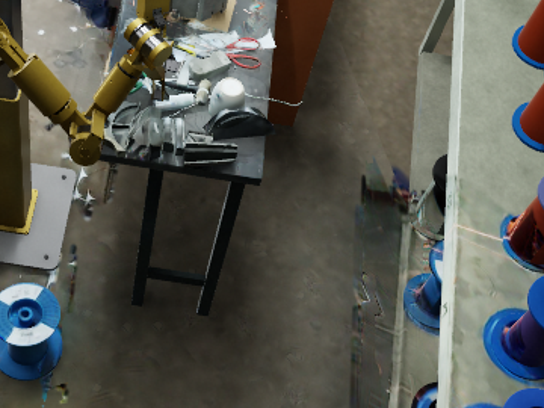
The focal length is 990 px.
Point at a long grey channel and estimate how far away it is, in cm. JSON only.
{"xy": [215, 154], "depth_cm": 271.7}
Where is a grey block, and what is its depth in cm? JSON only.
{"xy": [195, 67], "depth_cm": 286.6}
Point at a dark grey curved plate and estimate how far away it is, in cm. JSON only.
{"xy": [250, 124], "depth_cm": 276.6}
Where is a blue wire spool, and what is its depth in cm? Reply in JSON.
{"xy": [21, 330], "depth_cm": 311.4}
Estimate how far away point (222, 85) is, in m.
2.745
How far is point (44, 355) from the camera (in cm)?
334.7
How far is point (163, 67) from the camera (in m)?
2.512
